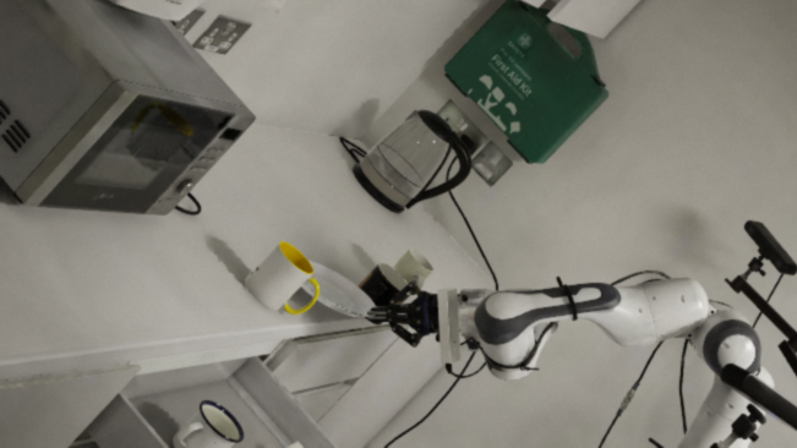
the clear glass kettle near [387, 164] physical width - 23 cm
